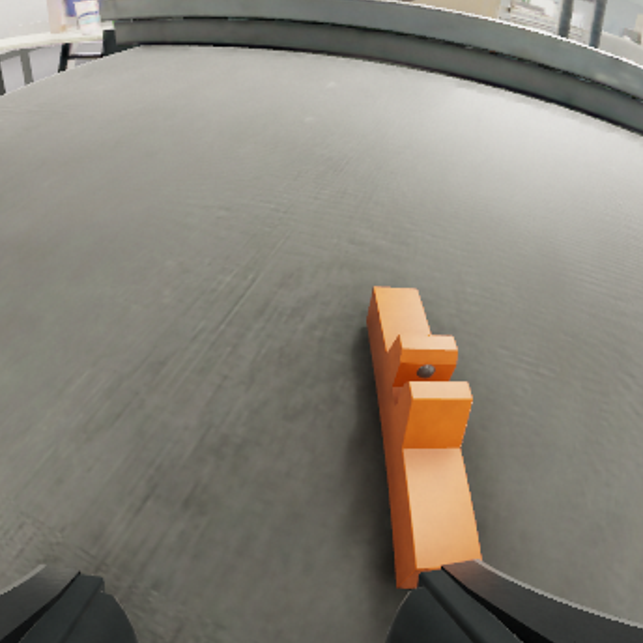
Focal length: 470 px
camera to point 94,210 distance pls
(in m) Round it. 0.22 m.
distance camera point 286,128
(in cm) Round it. 32 cm.
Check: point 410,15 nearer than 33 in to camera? Yes.
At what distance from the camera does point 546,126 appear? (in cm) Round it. 42 cm.
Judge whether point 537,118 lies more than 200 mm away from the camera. Yes.
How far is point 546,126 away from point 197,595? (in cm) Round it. 50 cm.
